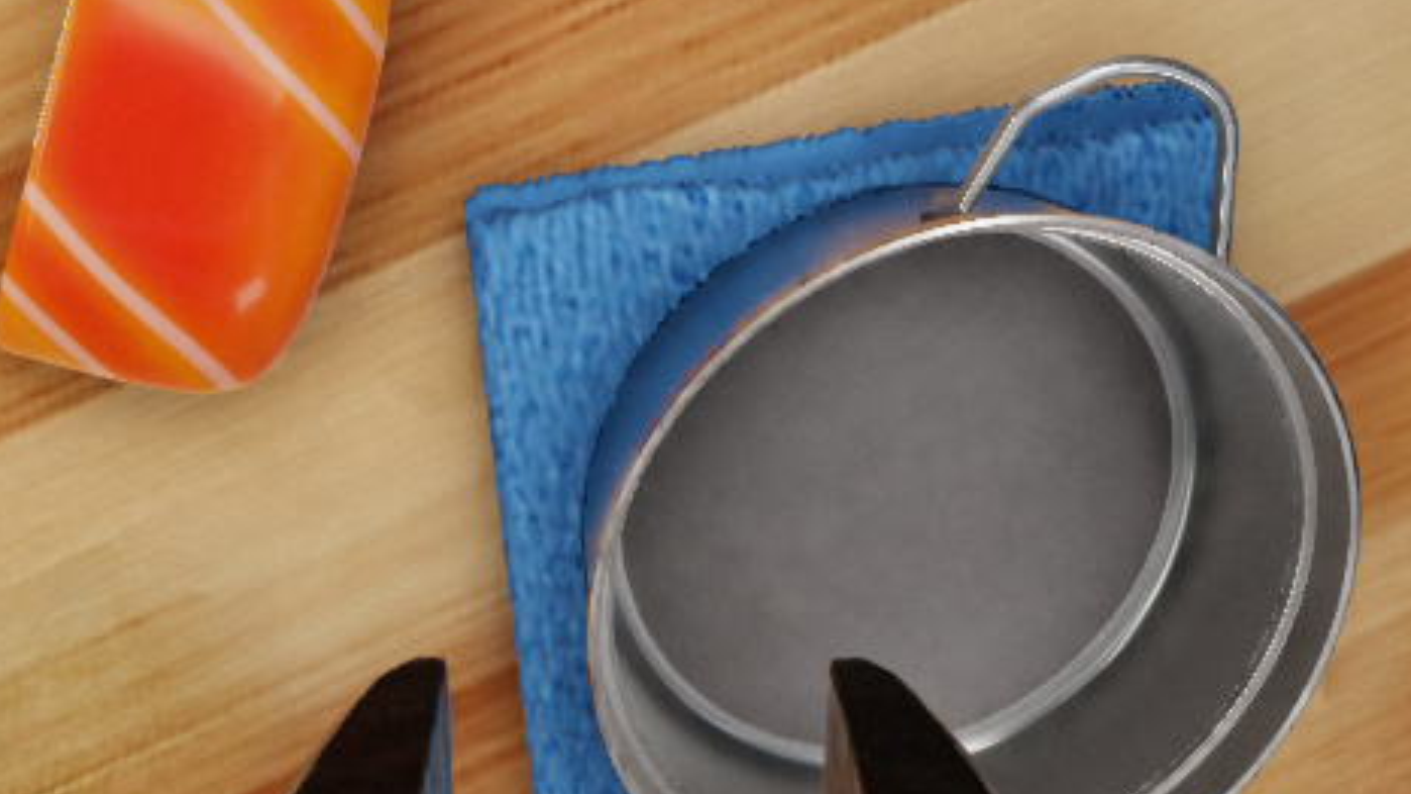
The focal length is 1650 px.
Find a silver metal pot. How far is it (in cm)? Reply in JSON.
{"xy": [931, 462], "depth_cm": 23.0}
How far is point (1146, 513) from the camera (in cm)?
23.9
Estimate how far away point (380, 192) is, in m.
0.205
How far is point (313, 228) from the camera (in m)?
0.178
